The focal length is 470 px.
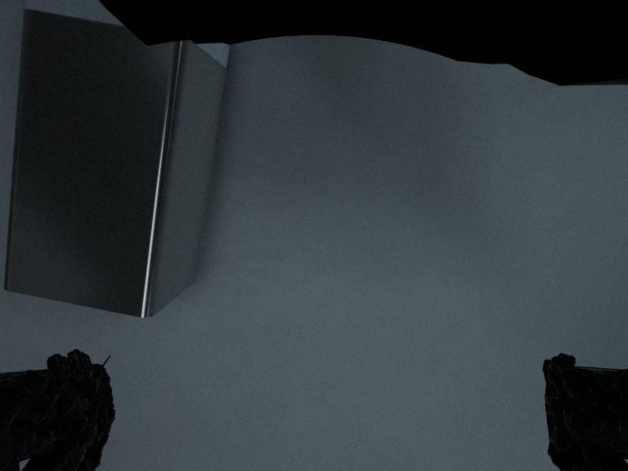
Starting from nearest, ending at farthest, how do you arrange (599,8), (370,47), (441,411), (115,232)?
(599,8), (115,232), (370,47), (441,411)

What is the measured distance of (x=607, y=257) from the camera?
22.1 cm

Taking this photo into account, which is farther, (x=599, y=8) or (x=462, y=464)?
(x=462, y=464)

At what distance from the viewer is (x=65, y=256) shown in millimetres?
174

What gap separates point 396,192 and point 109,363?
171mm

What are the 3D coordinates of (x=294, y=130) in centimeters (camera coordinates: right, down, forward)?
(-0.9, -4.9, 22.0)

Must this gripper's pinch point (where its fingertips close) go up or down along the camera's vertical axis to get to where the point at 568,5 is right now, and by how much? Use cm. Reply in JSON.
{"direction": "up", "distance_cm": 4.2}

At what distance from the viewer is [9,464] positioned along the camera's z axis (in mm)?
71

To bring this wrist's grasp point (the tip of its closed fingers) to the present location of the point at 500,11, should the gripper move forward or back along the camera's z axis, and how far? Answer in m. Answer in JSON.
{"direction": "back", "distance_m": 0.084}

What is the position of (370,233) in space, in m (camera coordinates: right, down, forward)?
(0.027, -0.001, 0.226)

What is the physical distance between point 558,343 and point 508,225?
2.50 inches

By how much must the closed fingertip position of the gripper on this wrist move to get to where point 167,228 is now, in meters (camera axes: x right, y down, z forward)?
(-0.057, -0.037, 0.076)

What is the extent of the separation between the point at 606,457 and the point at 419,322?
15.1 cm

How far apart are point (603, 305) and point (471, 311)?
0.061 metres

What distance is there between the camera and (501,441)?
0.239 metres

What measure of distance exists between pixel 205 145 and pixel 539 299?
171 mm

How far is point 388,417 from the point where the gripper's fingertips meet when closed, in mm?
155

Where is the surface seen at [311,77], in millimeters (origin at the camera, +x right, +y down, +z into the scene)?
(-1, -72, 216)

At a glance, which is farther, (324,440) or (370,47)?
(324,440)

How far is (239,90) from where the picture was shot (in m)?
0.219

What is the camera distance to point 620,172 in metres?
0.214

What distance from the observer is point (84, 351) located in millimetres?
245

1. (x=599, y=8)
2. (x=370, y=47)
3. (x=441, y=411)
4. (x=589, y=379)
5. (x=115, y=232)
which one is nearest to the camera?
(x=599, y=8)

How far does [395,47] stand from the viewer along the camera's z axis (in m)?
0.211

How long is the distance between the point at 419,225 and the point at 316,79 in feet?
0.272

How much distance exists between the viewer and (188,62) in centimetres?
16.6

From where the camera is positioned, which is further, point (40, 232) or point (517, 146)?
point (517, 146)
